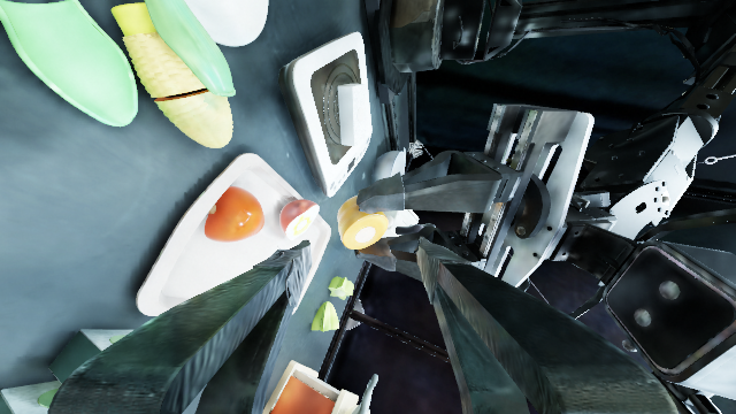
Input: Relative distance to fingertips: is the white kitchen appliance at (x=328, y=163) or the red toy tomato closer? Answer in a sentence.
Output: Go with the red toy tomato.
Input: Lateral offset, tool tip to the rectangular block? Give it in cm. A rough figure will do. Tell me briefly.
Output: Close to 2 centimeters to the left.
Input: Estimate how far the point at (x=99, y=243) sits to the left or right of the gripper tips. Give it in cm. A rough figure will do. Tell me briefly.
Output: Maybe 16 centimeters to the left.
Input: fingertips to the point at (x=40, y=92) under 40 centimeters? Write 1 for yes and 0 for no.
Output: 1
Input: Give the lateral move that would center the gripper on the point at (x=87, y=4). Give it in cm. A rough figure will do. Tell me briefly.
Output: Probably 14 centimeters to the left.
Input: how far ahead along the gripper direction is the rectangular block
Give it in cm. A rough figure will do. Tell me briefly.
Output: 20 centimeters.
